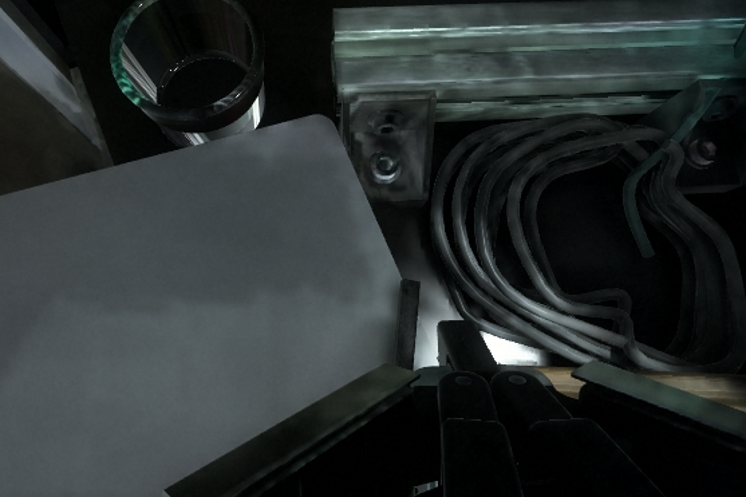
Input: Would a 8 inches advance of the TCP along its approach vector fall short of the glass located at <192, 98>? Reply YES or NO.
Output: NO
Input: What lateral and vertical jog brings the TCP onto the line toward the glass located at <192, 98> (inches)? Answer in a sentence.
Output: Slide 4.6 inches to the left and 3.2 inches up.
Input: how should the end effector move to reach the point at <268, 182>, relative to itself
In inches, please. Answer in a sentence.
Output: 2.7 inches to the left, 1.8 inches up and 2.1 inches forward to get there.
Input: What would it take, sideways and vertically, for the arm to point at the point at <425, 177> (inches)? Reply in plain English.
Output: Needs 0.1 inches to the left and 1.8 inches up to point at the point at <425, 177>.
Input: If the end effector wanted to touch the point at <682, 42>, how should it shift along each of its own axes (inches)? Reply in plain English.
Output: Looks like 4.6 inches to the right, 4.2 inches up and 4.0 inches forward.
Input: What's the distance from my viewpoint to the grey cable coil located at <555, 332> (inches)? Answer in a sentence.
Output: I'd estimate 8.9 inches.
Input: The grey cable coil located at <555, 332>, left of the hand or right of it? Tell me briefly.
Output: Right.
Input: Along the line the hand is pointing, how far ahead of the fingertips does the thin black strip located at <409, 306> lie (inches)? Answer in a sentence.
Output: The thin black strip located at <409, 306> is 1.5 inches ahead.
